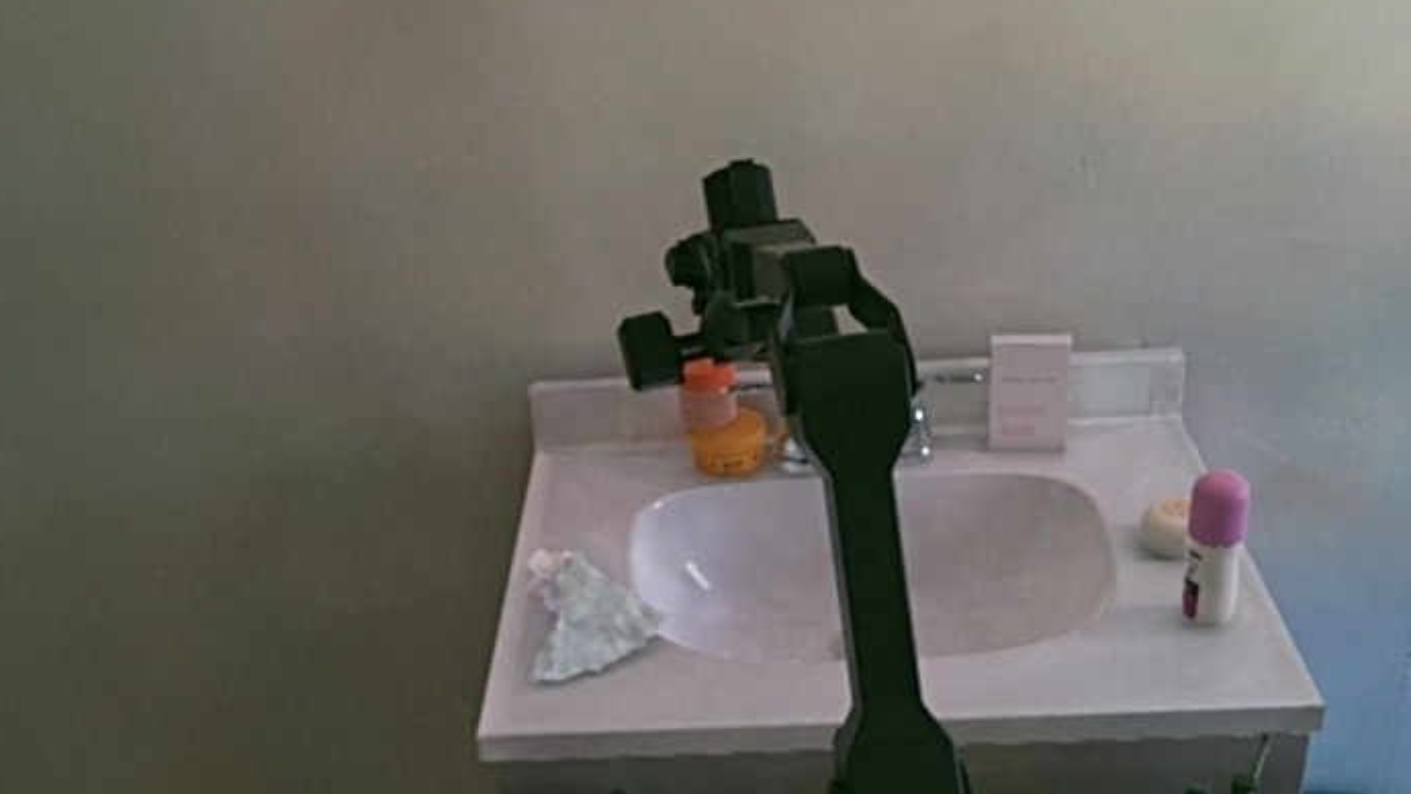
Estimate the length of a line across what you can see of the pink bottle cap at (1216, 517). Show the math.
True size ≈ 5.6 cm
Endpoints: (1214, 546), (1222, 470)
Apparent size = sqrt((1222 - 1214)^2 + (546 - 470)^2) = 76 px
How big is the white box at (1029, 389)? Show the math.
True size ≈ 11.0 cm
Endpoints: (1027, 451), (1031, 333)
Apparent size = sqrt((1031 - 1027)^2 + (451 - 333)^2) = 118 px
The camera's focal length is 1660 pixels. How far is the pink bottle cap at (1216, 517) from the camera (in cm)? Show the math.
Depth = focal length * true size / apparent size = 1660 * 5.6 / 76 = 122.3 cm
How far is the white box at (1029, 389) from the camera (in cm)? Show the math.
Depth = focal length * true size / apparent size = 1660 * 11.0 / 118 = 154.7 cm
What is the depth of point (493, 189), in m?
1.501
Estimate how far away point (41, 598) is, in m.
1.776
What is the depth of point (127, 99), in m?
1.480
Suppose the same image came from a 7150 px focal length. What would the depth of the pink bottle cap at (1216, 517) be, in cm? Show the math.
Depth = focal length * true size / apparent size = 7150 * 5.6 / 76 = 526.8 cm
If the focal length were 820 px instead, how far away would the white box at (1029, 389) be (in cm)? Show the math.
Depth = focal length * true size / apparent size = 820 * 11.0 / 118 = 76.4 cm
